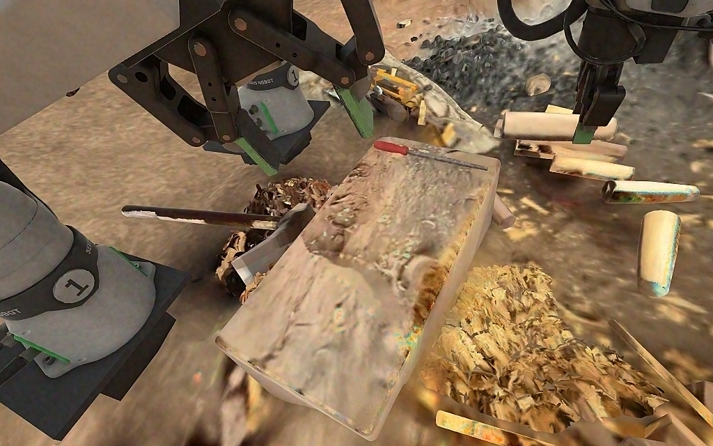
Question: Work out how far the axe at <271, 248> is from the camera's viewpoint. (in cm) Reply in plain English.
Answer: It's about 57.4 cm away.

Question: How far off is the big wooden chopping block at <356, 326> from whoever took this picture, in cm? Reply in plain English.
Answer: It's about 37.1 cm away.

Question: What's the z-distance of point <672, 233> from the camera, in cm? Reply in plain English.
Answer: It's roughly 52.1 cm from the lens.

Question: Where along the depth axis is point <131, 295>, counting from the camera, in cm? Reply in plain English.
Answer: The camera is 46.6 cm from point <131, 295>.

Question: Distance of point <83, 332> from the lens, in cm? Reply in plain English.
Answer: Depth: 42.0 cm.

